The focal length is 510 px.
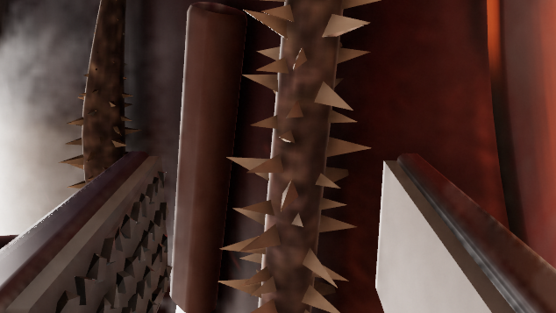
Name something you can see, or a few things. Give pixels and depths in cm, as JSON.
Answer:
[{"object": "knife", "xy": [208, 126], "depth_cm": 13.8}, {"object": "thorny branch", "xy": [96, 145], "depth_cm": 17.6}]

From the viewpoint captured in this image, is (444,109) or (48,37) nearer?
(444,109)

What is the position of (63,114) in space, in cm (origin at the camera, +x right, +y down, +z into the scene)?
(-10.2, -2.0, 24.2)

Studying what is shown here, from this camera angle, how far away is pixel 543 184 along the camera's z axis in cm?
10.0

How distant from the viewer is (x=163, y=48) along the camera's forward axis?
0.552ft

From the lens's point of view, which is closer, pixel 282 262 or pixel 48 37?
pixel 282 262

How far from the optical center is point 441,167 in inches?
4.00

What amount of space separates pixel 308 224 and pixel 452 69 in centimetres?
4.3

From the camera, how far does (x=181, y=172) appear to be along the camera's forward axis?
0.494ft

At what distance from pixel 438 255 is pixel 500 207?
4.4 cm

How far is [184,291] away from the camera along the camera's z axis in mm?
162

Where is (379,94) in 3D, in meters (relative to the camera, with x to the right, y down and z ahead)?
(0.022, -0.013, 0.109)

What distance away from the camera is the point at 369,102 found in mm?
112

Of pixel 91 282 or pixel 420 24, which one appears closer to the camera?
pixel 91 282

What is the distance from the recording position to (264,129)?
0.455ft

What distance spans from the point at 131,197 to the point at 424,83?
61 mm

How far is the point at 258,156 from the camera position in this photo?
0.142m
